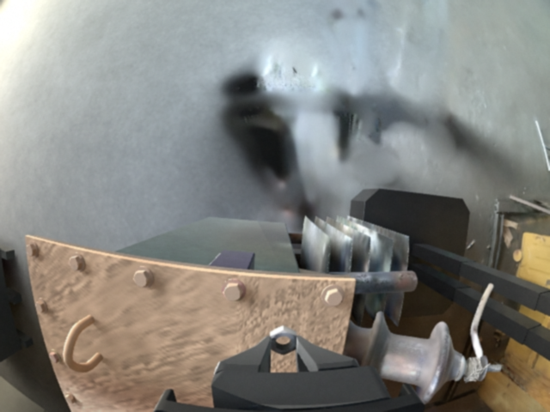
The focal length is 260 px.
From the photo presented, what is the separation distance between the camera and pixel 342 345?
0.793 feet

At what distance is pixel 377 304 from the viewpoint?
0.568 m

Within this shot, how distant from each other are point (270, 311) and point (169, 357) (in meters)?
0.138

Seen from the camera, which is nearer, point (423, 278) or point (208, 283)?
point (208, 283)

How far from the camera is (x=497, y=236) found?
1.270 meters

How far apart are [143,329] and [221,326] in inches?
3.80

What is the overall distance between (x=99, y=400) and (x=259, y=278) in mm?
352

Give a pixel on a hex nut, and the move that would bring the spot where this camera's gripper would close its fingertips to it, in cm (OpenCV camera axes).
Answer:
(291, 347), offset (0.6, 0.0, -0.6)

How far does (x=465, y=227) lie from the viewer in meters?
1.031

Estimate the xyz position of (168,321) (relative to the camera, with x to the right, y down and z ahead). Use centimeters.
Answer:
(-11.5, 12.5, 24.0)

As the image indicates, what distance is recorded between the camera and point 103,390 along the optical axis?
0.815 feet

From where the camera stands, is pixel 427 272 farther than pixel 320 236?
Yes

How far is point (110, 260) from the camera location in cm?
23.7

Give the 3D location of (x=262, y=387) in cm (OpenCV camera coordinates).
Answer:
(-0.5, 7.2, 8.3)

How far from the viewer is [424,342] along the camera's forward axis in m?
0.293

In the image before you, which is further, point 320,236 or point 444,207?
point 444,207

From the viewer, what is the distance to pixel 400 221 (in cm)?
103.3
